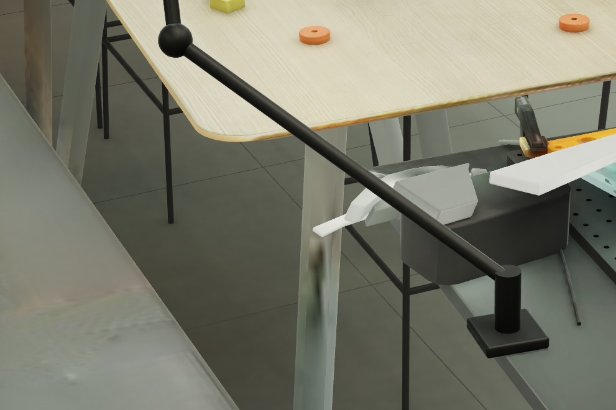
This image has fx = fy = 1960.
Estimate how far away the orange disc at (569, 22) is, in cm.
227.6
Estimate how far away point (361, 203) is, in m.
1.94
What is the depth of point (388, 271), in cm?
345.0
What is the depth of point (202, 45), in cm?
231.3
